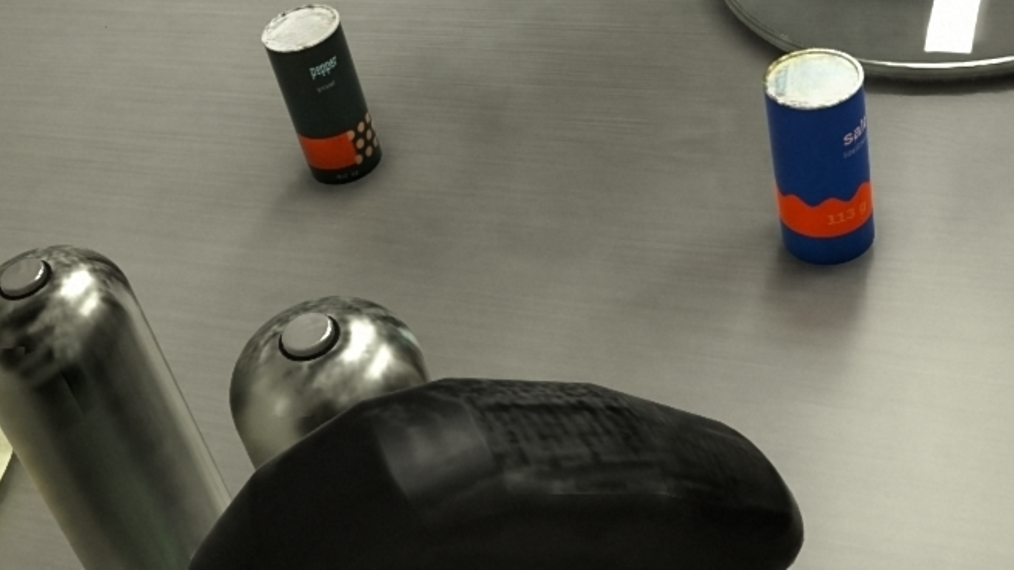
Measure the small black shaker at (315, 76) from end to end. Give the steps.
Actual size ≈ 9.5 cm
Edge pixels: (293, 7), (350, 182)
Size in pixels = √((350 - 293)² + (182 - 7)²) = 184 px
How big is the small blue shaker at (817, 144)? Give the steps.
Actual size ≈ 9.5 cm
Edge pixels: (810, 49), (826, 264)
Size in pixels = √((826 - 810)² + (264 - 49)²) = 216 px
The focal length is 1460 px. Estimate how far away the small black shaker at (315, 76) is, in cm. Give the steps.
Distance = focal length · actual size / size in pixels = 1460 · 9.5 / 184 = 75.4 cm
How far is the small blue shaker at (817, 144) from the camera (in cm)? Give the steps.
Distance = focal length · actual size / size in pixels = 1460 · 9.5 / 216 = 64.2 cm
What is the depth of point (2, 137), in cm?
88.4
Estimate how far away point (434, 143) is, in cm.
77.4
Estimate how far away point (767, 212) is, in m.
0.67
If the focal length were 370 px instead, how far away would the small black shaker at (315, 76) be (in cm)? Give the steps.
Distance = focal length · actual size / size in pixels = 370 · 9.5 / 184 = 19.1 cm
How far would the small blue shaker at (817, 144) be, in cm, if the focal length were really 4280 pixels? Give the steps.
Distance = focal length · actual size / size in pixels = 4280 · 9.5 / 216 = 188.2 cm
